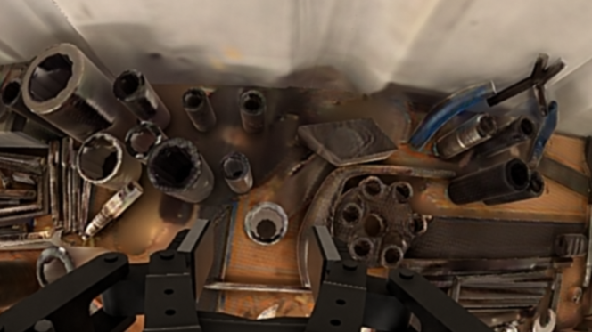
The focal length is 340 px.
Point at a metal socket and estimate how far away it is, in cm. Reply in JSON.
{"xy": [267, 219], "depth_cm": 21.8}
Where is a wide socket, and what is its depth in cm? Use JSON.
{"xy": [96, 159], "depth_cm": 22.2}
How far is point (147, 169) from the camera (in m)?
0.185
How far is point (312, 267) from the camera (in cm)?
13.9
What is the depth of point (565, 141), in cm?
25.3
